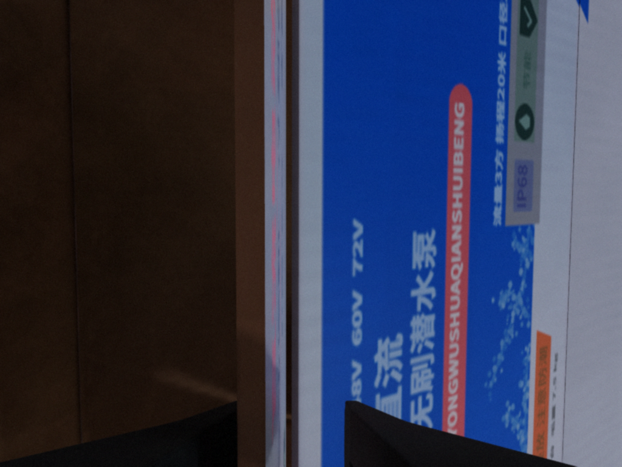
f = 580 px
Need to align with the surface at 615,83: what's my horizontal and vertical correction?

6.7 inches to the right; 3.4 inches up

For the fingers to point straight at the surface at 401,199, how much horizontal and vertical travel is needed?

1.4 inches to the right; 1.5 inches up

if the hand moves 2 inches straight ahead, does it still fall short of the surface at 543,422
Write 1 for yes and 0 for no.

1

I'm aiming for the surface at 543,422: left or right from here?

right

Report the distance the surface at 615,83 lies ahead of the fingertips along the gripper's heading.

8.3 inches

